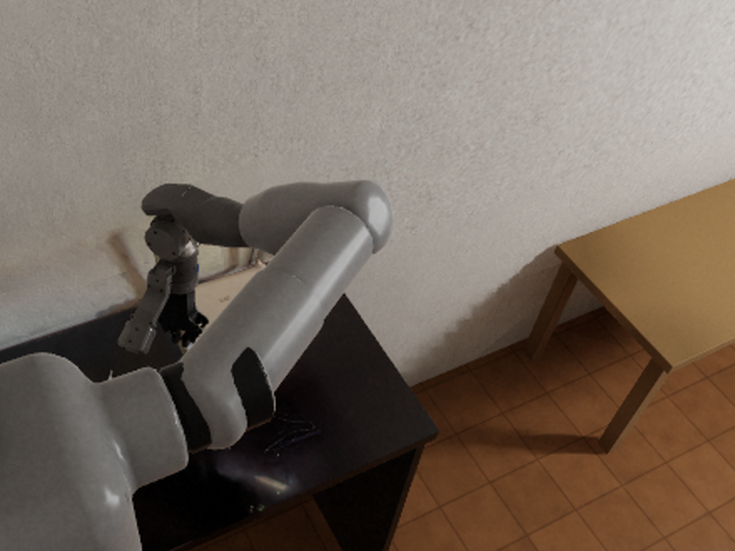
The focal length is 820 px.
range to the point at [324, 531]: 2.01 m
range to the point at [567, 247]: 2.12 m
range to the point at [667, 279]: 2.09 m
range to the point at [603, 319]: 2.58 m
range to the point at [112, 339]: 1.41 m
